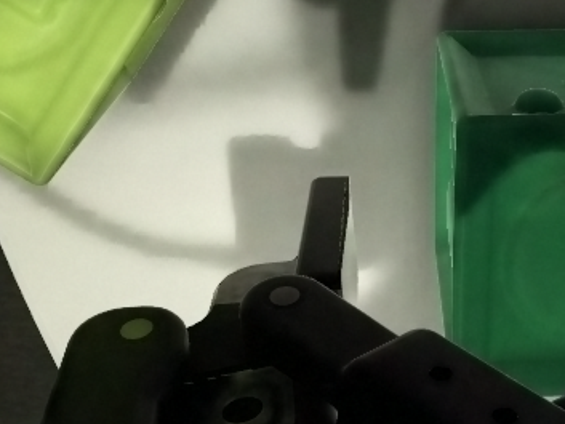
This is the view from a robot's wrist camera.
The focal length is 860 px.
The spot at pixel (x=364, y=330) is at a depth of 10.6 centimeters.
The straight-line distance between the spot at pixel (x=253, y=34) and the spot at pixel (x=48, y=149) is 5.9 centimeters.
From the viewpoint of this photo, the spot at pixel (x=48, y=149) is 13.8 centimeters away.
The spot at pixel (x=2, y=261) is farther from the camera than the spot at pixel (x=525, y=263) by 96.0 centimeters.
